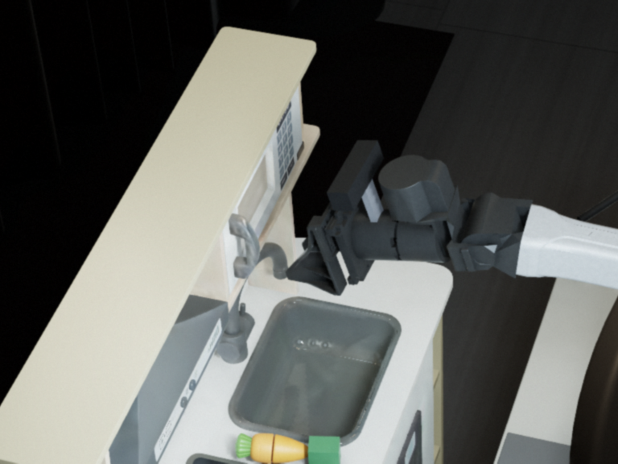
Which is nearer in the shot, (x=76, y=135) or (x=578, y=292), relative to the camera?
(x=578, y=292)

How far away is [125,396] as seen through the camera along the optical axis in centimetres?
201.4

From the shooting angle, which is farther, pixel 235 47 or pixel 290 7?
pixel 290 7

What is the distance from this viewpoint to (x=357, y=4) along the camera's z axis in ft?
13.256

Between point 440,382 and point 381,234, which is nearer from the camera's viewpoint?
point 381,234

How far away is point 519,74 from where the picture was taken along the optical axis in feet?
12.688

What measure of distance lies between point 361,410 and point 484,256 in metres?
0.566

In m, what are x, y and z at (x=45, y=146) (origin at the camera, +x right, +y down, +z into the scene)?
(-0.493, -0.160, 3.661)

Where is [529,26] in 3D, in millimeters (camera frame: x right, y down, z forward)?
(451, -418, 3976)

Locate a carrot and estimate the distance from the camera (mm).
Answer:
[282, 444], 2436 mm

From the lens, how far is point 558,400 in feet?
8.763

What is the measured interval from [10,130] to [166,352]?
1.514m

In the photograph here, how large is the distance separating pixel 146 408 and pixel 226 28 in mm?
560

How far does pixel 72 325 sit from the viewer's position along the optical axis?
2093 millimetres

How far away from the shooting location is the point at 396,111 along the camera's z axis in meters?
3.795

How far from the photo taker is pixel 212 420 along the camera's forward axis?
251.6 cm

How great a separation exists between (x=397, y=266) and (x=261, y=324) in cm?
21.3

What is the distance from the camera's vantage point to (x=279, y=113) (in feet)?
7.644
